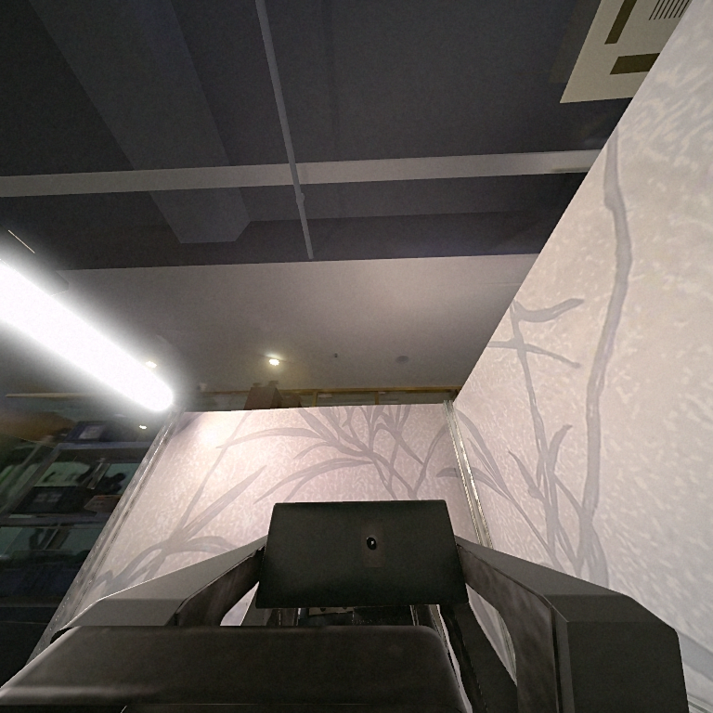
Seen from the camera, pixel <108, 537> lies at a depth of 59.8 cm.
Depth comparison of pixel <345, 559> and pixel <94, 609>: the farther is pixel <345, 559>.
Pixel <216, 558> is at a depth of 6.8 cm.
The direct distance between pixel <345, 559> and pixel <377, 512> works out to 1.7 cm.
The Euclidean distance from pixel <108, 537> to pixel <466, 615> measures 96.2 cm.
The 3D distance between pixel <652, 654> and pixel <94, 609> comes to 10.5 cm.
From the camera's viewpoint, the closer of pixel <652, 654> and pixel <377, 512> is pixel <652, 654>.
